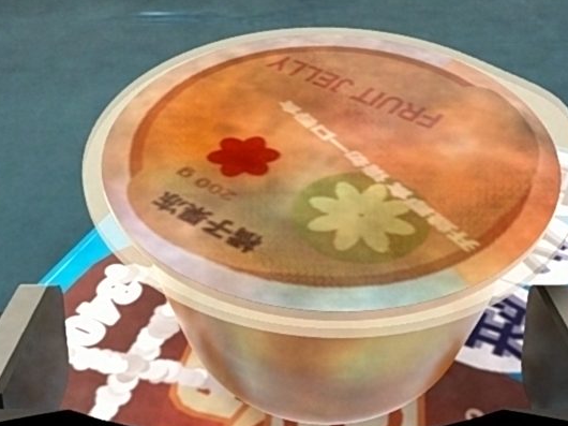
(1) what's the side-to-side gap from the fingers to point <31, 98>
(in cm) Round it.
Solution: Left 11 centimetres
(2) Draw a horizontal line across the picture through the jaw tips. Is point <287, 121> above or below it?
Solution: Above
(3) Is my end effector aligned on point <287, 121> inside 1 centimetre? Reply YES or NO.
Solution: NO
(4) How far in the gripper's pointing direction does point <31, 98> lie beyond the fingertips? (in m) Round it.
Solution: About 0.21 metres
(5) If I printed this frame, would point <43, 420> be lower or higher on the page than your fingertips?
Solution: Lower
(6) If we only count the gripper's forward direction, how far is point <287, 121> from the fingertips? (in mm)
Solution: About 15 millimetres
